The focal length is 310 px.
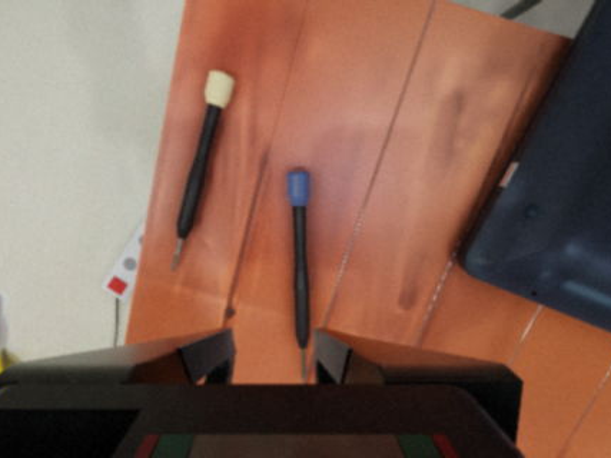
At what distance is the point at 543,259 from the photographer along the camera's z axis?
0.17 metres

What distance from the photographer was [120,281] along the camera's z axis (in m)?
0.61

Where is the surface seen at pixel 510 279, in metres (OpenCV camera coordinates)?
(0.107, 0.027, 0.174)

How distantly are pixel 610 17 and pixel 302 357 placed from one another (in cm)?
22.3

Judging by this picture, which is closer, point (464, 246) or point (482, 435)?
point (482, 435)

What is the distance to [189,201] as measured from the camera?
16.5 cm

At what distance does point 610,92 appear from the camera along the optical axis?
5.94 inches

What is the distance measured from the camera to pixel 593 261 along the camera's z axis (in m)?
0.17

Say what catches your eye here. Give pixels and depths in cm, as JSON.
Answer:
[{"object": "small black handled screwdriver", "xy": [299, 202], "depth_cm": 16.7}, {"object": "dark flat rectangular panel", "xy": [543, 105], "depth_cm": 16.3}]

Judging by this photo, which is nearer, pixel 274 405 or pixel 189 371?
pixel 274 405

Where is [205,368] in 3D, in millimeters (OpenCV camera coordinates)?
(-26, 36, 79)

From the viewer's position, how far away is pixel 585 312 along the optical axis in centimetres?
18.1

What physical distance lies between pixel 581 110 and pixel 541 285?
0.09 meters

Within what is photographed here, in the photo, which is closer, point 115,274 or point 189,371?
point 189,371

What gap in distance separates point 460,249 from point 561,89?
3.46 inches

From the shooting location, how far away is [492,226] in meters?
0.17

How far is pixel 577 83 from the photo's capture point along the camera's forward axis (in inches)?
6.07
